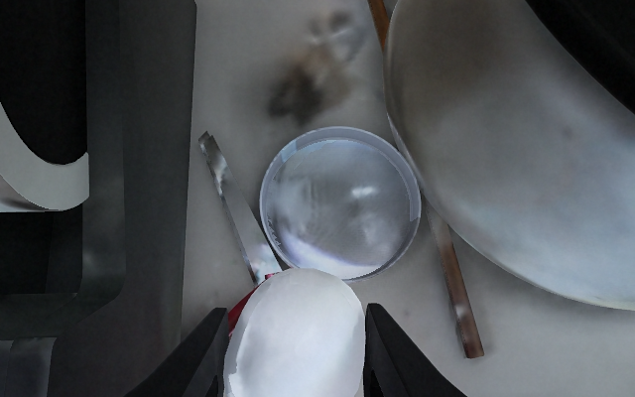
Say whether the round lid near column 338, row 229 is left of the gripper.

no

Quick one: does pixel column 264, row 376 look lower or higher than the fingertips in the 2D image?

Pixel column 264, row 376 is lower in the 2D image.

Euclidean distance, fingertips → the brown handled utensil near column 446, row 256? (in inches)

It's 4.4 inches.

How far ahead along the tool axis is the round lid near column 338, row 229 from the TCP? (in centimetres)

Estimated 9.4 centimetres.

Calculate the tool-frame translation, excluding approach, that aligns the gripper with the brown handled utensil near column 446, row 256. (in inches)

Go 2.4 inches right and 1.7 inches down.

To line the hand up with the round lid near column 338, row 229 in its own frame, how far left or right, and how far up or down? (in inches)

You'd move 0.6 inches right and 1.4 inches down.

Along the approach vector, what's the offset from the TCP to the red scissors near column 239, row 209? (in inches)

About 3.8 inches, forward only.

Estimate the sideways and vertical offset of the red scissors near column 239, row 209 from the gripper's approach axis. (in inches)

It's 1.1 inches left and 1.0 inches down.

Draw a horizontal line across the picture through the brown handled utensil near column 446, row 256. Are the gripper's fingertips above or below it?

In the picture, the gripper's fingertips are below the brown handled utensil near column 446, row 256.

